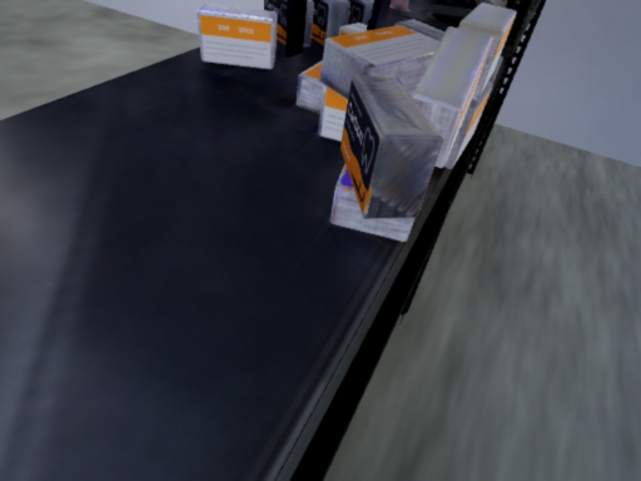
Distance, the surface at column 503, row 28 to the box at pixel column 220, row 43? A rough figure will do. Roughly 31 centimetres in a straight line.
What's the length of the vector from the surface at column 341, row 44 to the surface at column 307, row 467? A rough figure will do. Roughly 51 centimetres.
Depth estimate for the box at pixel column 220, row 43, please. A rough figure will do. The camera is 48 centimetres from the box at pixel column 220, row 43.
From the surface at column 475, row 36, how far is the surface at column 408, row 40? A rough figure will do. Just about 6 centimetres.
